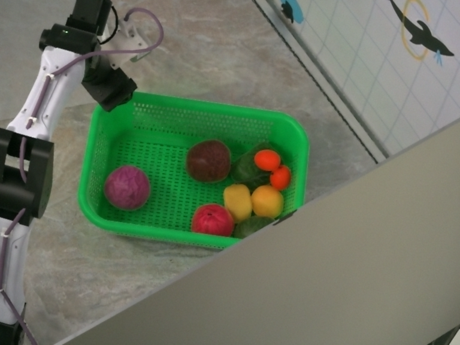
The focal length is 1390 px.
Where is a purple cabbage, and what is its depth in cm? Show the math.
Pixel: (133, 182)
Edge pixels: (107, 177), (148, 198)
Apparent size = sqrt((148 - 107)^2 + (198 - 177)^2) = 46 px
True size ≈ 7.8 cm
Depth = focal length * true size / apparent size = 1390 * 7.8 / 46 = 235.7 cm
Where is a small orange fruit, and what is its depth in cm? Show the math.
Pixel: (263, 198)
Edge pixels: (251, 201), (283, 201)
Apparent size = 283 - 251 = 32 px
True size ≈ 5.4 cm
Depth = focal length * true size / apparent size = 1390 * 5.4 / 32 = 234.6 cm
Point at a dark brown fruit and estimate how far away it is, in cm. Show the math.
Pixel: (210, 158)
Edge pixels: (185, 161), (230, 161)
Apparent size = 230 - 185 = 45 px
True size ≈ 7.9 cm
Depth = focal length * true size / apparent size = 1390 * 7.9 / 45 = 244.0 cm
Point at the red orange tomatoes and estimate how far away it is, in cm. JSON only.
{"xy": [278, 172], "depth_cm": 237.1}
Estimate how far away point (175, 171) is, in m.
2.434
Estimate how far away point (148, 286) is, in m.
2.337
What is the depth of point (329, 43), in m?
2.528
